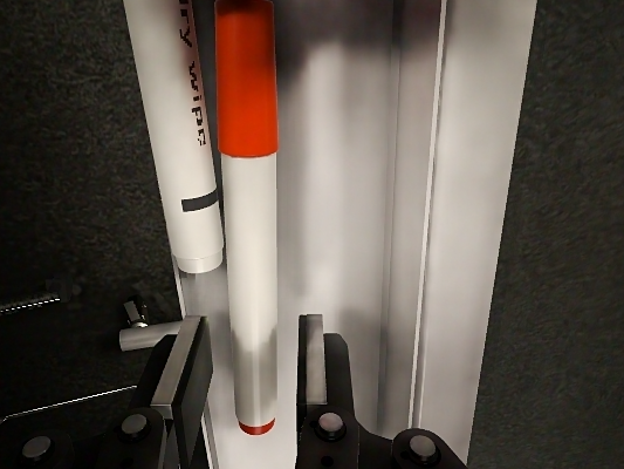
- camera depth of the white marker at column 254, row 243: 12.7 cm
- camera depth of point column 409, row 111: 12.7 cm
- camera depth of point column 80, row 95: 70.2 cm
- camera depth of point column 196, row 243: 12.3 cm
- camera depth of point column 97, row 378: 91.3 cm
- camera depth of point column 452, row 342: 14.7 cm
